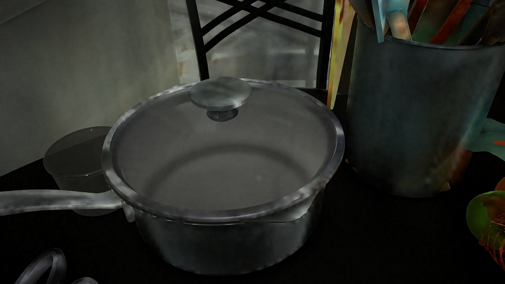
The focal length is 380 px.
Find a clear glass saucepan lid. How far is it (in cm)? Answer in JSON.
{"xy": [235, 161], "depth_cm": 27.4}
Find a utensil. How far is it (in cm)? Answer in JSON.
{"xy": [397, 14], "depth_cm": 28.6}
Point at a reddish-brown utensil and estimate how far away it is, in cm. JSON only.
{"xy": [440, 34], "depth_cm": 37.2}
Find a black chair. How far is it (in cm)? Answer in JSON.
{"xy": [199, 46], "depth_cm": 106.3}
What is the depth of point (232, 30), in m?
1.116
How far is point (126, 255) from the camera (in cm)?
33.4
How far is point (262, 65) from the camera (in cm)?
149.9
